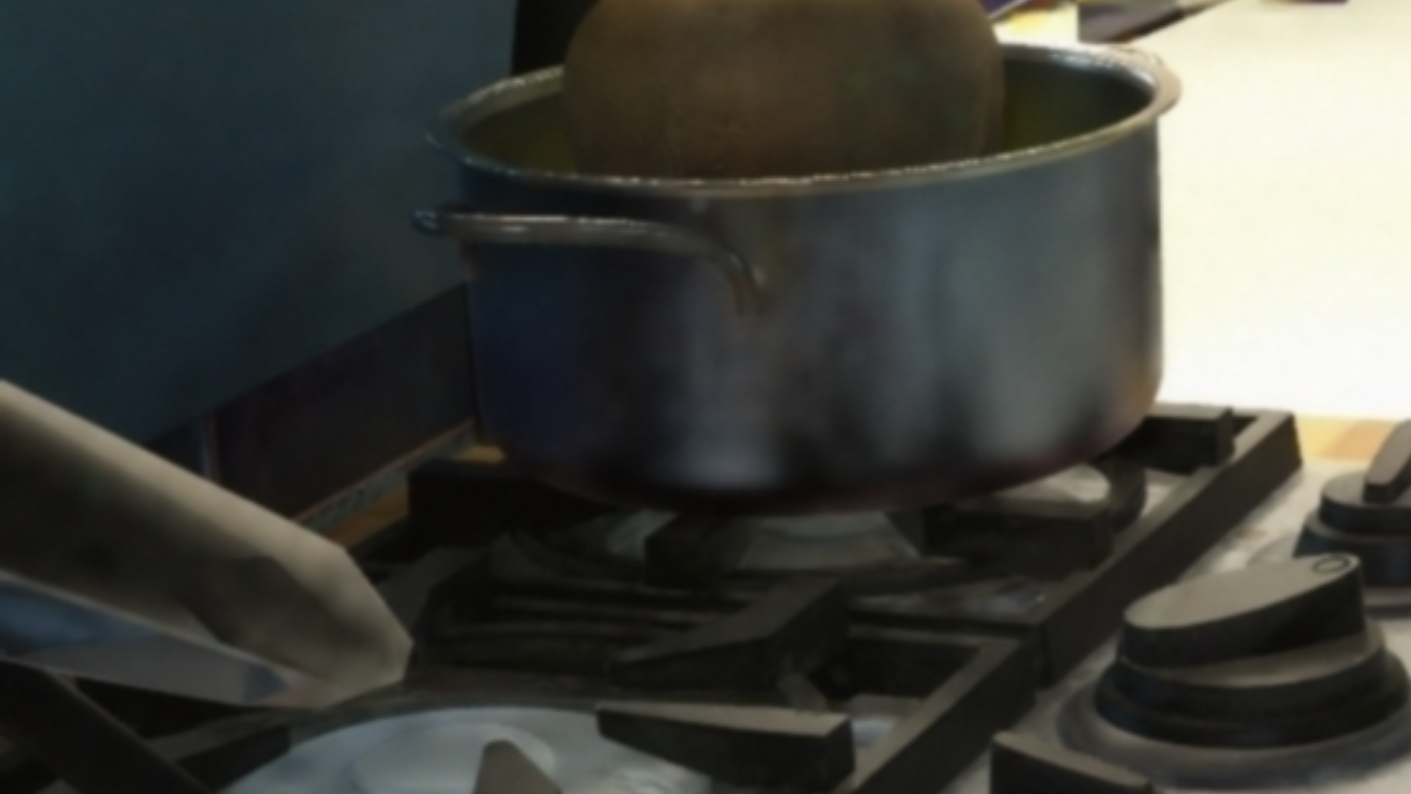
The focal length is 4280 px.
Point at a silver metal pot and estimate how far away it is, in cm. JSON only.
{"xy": [957, 306], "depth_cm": 71.3}
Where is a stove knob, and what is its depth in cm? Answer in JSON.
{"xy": [1306, 681], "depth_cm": 65.8}
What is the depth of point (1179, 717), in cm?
66.1
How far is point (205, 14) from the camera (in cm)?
74.6
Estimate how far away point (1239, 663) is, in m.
0.664
